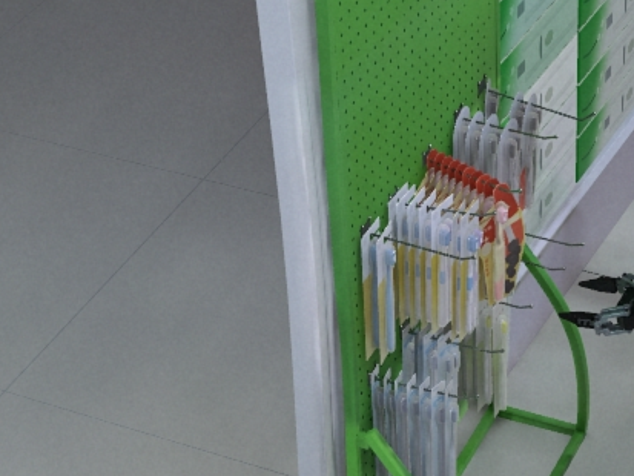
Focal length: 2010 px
### distance from camera to pixel (392, 9)? (in feet) Roughly is fine. Answer in JSON.
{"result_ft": 10}

### What depth does the camera see pixel (507, 48) at? (in feet) Roughly is fine. Answer in JSON.
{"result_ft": 12}

### Judging from the image, how far is pixel (36, 201) from pixel (392, 9)? (in feet) Roughly is fine. Answer in JSON.
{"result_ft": 6}

### dist pixel (269, 214) to pixel (419, 186)? (in feet) Roughly is fine. Answer in JSON.
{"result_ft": 4}

### I'd like the distance from the camera to pixel (415, 42). (in feet) Roughly is fine. Answer in JSON.
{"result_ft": 10}

### For this photo, is pixel (419, 186) or pixel (36, 201) closer to the camera? Answer in JSON.
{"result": "pixel (419, 186)"}

### How far does the camera sit from pixel (68, 295)? (in feet) Roughly is fine. Answer in JSON.
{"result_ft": 14}

